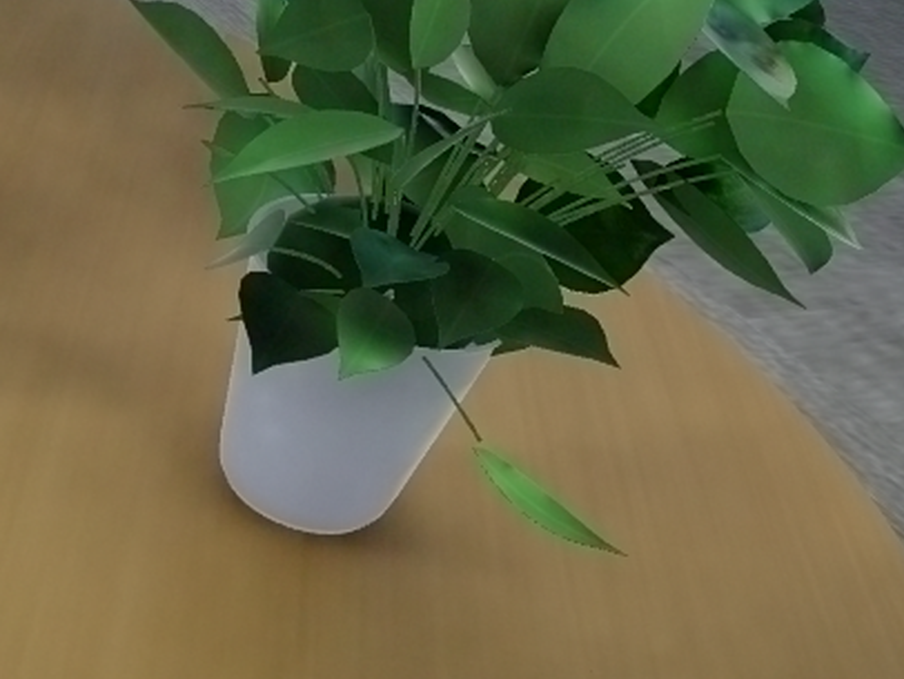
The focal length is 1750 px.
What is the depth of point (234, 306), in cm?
85.1
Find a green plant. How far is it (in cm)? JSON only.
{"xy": [611, 43], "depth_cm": 60.6}
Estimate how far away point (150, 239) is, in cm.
87.8
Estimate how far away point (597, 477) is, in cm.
83.5
